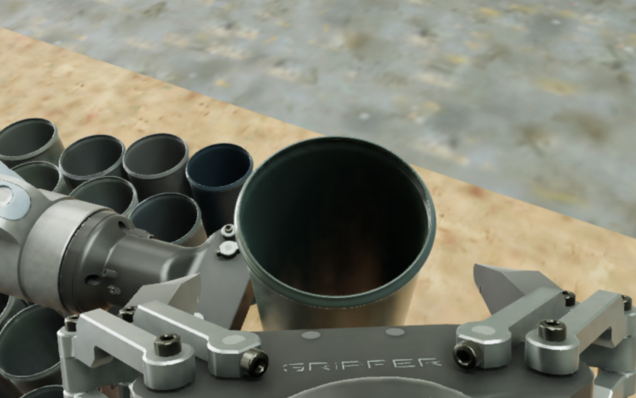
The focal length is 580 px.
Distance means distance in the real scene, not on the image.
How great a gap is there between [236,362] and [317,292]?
0.30m

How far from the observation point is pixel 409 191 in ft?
0.90

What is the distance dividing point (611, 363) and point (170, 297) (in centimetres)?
12.3

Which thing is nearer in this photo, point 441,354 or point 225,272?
point 441,354

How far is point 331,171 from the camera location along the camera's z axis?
0.978 ft

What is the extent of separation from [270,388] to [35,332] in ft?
2.00

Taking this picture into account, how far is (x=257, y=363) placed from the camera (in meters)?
0.12

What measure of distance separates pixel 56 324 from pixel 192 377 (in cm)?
59.9

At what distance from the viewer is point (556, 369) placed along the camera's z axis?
11.3 centimetres

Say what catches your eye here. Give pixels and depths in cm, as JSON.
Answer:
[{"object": "cylinder", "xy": [376, 218], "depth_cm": 32.0}]

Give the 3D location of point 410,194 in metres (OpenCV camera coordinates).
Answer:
(0.044, -0.002, 0.275)

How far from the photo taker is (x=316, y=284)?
15.99 inches

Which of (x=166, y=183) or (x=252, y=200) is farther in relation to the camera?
(x=166, y=183)

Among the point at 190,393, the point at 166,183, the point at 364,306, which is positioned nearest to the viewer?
the point at 190,393

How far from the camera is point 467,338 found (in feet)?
0.39

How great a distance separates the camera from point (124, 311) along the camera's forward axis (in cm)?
15.1

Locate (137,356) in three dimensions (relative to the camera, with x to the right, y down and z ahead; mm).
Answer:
(-37, 32, 119)

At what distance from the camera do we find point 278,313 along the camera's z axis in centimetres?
26.1
